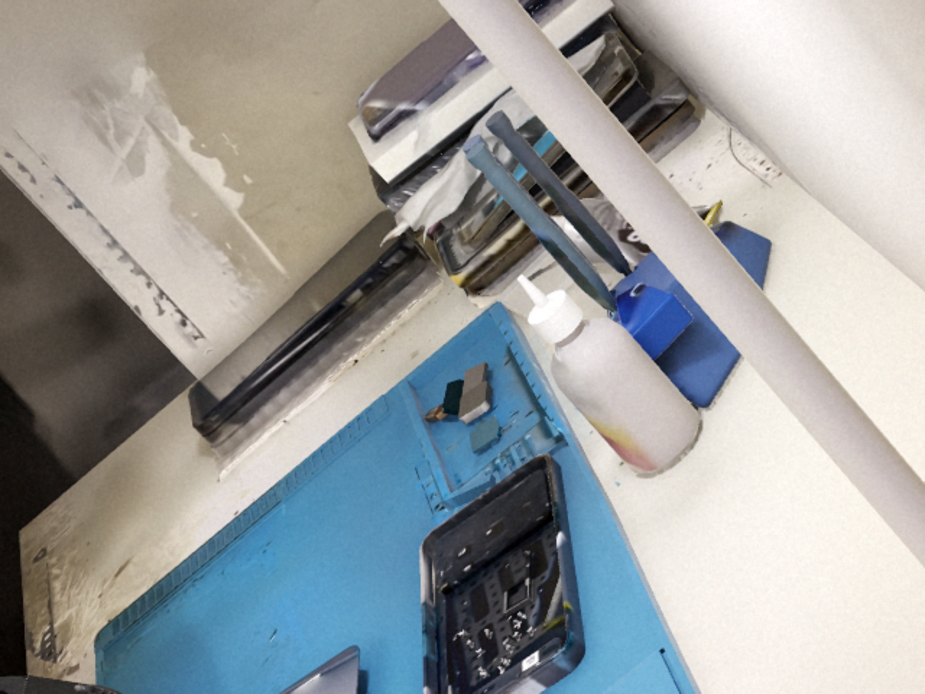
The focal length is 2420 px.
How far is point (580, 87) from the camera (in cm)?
47.9
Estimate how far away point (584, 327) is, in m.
1.018
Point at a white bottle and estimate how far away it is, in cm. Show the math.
Pixel: (635, 430)
Opposite edges: (571, 334), (678, 458)
Size in pixels = √((678 - 571)² + (458 - 334)²) = 164 px
Actual size ≈ 7.2 cm
Depth = focal length × actual size / size in pixels = 2420 × 7.2 / 164 = 106.2 cm
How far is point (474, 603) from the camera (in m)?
1.050
